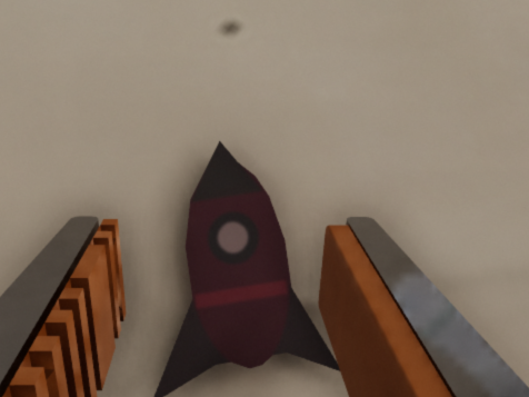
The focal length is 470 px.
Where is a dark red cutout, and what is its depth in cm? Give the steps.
Pixel: (237, 280)
Opposite edges: (206, 167), (241, 365)
Apparent size = √((241 - 206)² + (365 - 167)²) = 201 px
Real size ≈ 3.7 cm
Distance = focal length · real size / apparent size = 470 · 3.7 / 201 = 8.7 cm
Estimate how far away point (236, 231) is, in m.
0.09
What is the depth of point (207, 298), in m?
0.08
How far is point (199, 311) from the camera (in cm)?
8.3
